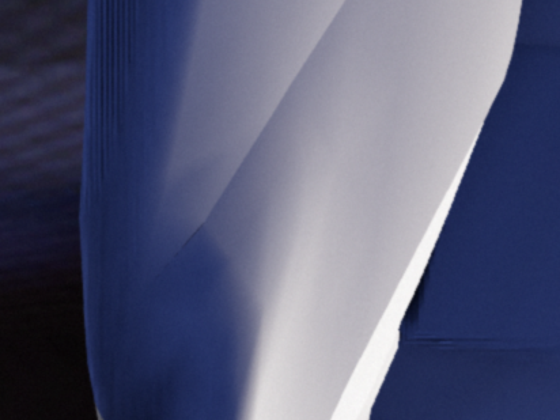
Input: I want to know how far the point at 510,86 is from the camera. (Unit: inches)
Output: 8.4 inches
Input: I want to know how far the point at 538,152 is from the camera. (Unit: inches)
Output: 8.6 inches
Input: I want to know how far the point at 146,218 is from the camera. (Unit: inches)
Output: 3.5 inches
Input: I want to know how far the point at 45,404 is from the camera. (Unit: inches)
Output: 22.8 inches
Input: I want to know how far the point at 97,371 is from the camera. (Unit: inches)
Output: 3.5 inches
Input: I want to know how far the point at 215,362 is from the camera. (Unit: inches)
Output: 3.9 inches
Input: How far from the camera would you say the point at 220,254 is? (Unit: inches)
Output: 3.9 inches
